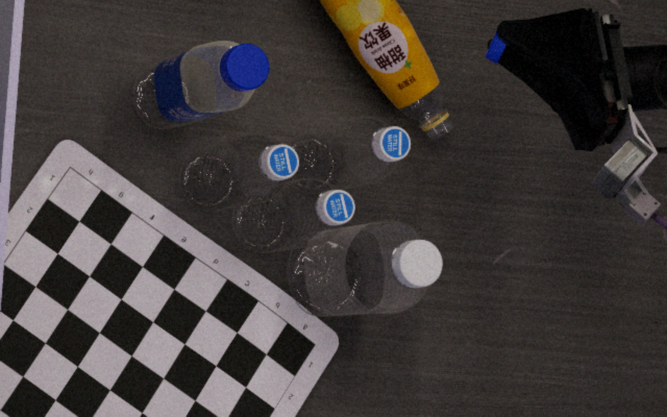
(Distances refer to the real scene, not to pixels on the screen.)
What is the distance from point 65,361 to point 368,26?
423 millimetres

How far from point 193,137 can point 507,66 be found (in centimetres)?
31.6

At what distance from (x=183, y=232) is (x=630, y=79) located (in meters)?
0.443

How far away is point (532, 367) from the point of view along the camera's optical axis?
227.0 cm

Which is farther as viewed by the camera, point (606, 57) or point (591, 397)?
point (591, 397)

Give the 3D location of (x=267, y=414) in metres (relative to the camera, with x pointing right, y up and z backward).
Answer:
(-0.062, -0.193, -2.159)

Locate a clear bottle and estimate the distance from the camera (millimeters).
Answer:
[223, 180], 2027 millimeters

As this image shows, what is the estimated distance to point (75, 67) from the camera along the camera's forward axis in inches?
83.19

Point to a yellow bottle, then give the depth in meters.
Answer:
(365, 28), 2.167 meters

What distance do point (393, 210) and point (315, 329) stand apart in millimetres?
143

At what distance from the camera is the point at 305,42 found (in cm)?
220.1

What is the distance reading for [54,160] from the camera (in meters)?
2.093

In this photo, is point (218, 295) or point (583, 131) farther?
point (218, 295)

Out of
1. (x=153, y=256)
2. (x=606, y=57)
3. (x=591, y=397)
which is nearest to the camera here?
(x=606, y=57)

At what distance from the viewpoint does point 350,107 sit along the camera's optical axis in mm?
2215

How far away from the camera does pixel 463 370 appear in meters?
2.241

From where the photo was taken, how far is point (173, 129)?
7.037ft

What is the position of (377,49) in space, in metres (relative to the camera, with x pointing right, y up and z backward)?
(0.042, 0.150, -2.171)

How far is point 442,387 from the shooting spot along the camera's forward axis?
2.231 meters
